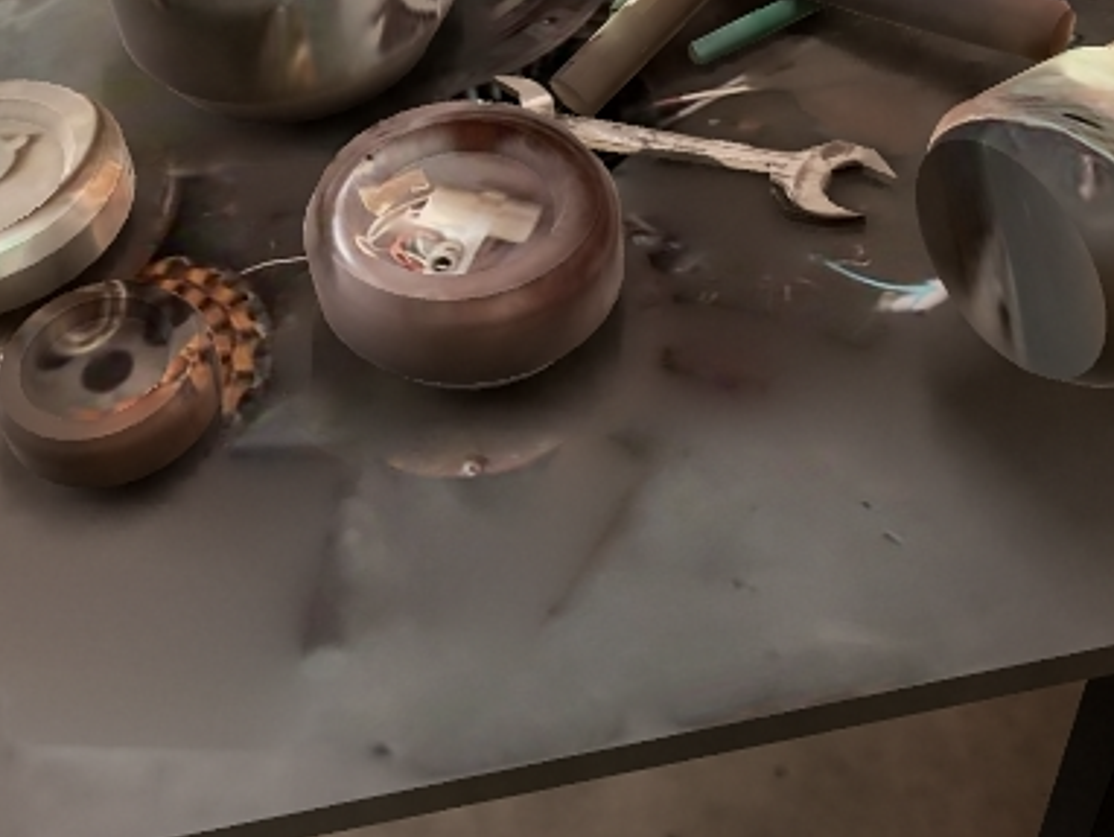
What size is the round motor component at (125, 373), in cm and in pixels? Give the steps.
Actual size: about 11.1 cm
Edges: (5, 434), (209, 332)
Size in the image = sqrt((209 - 5)^2 + (434 - 332)^2) = 228 px
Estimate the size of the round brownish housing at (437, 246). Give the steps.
Actual size: about 15.5 cm
Edges: (306, 257), (621, 232)
Size in the image = sqrt((621 - 306)^2 + (257 - 232)^2) = 316 px
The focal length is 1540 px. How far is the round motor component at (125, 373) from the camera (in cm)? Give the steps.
Depth = focal length * actual size / size in the image = 1540 * 11.1 / 228 = 75.0 cm
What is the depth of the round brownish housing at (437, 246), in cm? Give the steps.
Depth = focal length * actual size / size in the image = 1540 * 15.5 / 316 = 75.5 cm
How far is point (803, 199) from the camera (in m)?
0.819
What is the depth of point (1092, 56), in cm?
63.3
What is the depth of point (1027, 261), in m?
0.629
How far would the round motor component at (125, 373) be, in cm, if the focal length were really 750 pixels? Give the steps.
Depth = focal length * actual size / size in the image = 750 * 11.1 / 228 = 36.5 cm
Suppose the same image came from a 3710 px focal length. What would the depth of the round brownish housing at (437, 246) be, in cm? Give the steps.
Depth = focal length * actual size / size in the image = 3710 * 15.5 / 316 = 182.0 cm
